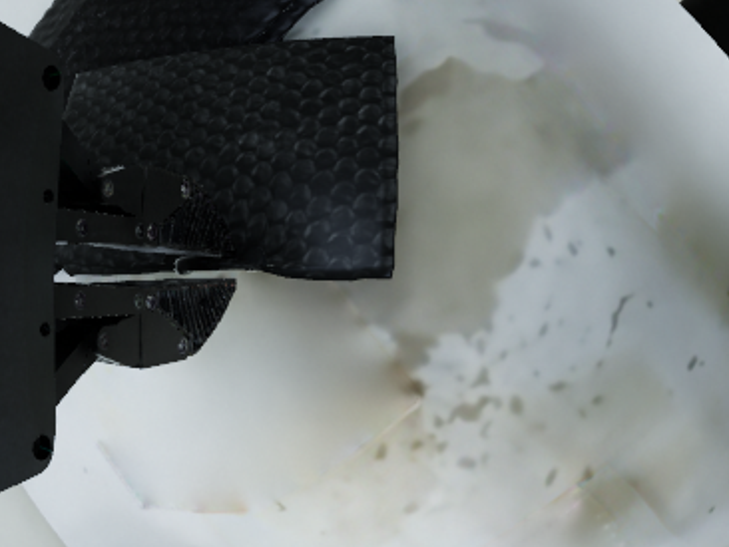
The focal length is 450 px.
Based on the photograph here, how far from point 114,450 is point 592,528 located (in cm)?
30.4

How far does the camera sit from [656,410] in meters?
0.207

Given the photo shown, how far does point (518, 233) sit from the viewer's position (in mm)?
217

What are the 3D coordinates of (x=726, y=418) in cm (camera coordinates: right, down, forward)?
(21.9, 9.5, 20.3)

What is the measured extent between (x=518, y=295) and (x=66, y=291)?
19.8cm

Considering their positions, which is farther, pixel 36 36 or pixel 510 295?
pixel 36 36

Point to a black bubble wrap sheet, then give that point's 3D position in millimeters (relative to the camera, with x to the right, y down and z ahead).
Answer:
(126, 2), at (-166, -182, 239)

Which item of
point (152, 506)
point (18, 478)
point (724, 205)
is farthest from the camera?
point (152, 506)

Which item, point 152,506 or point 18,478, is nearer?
point 18,478

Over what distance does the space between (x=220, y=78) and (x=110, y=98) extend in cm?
7.3

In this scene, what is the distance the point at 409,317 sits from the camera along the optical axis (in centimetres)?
22.8

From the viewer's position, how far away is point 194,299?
0.499 ft

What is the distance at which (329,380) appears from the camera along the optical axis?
9.19 inches

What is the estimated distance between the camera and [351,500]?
232 mm

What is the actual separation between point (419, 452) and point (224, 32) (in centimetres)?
26.1

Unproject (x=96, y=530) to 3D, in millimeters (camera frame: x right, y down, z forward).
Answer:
(-200, 199, 260)

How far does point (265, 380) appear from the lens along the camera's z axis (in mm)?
238

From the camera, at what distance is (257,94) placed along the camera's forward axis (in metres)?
0.210
